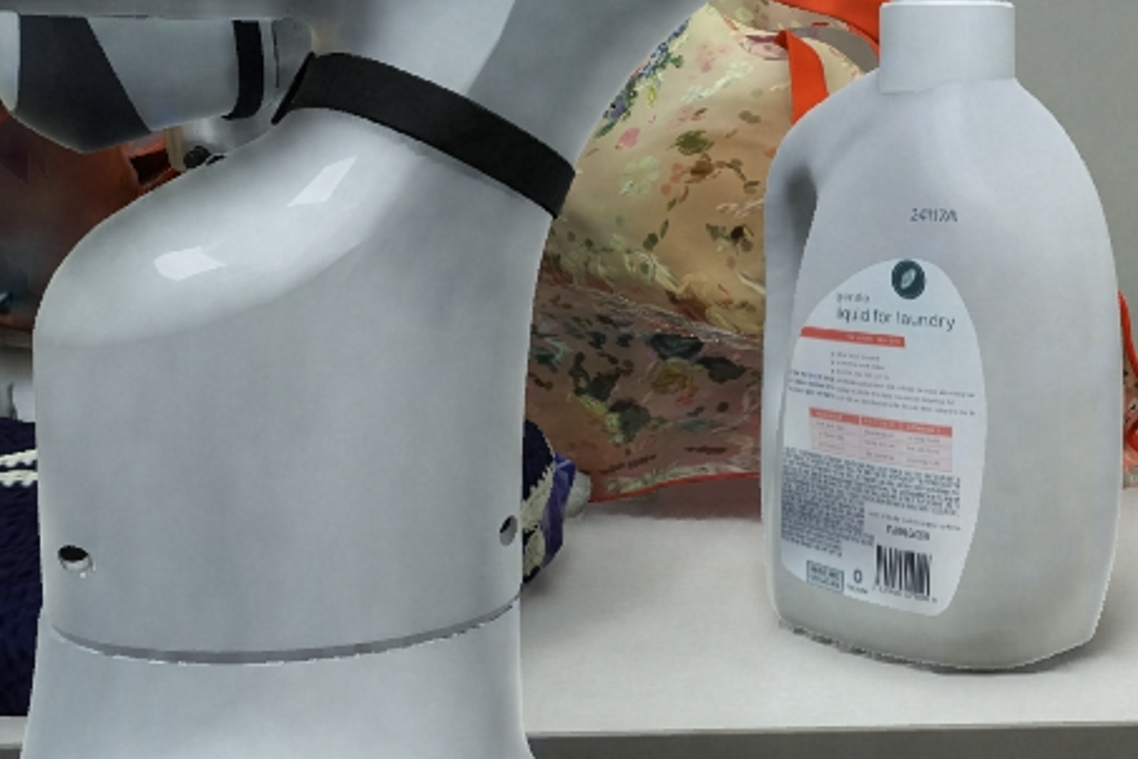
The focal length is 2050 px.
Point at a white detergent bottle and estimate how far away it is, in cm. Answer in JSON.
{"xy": [991, 446], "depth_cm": 82.0}
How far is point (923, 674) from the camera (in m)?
0.842
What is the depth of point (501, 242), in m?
0.460
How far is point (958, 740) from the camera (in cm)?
77.5
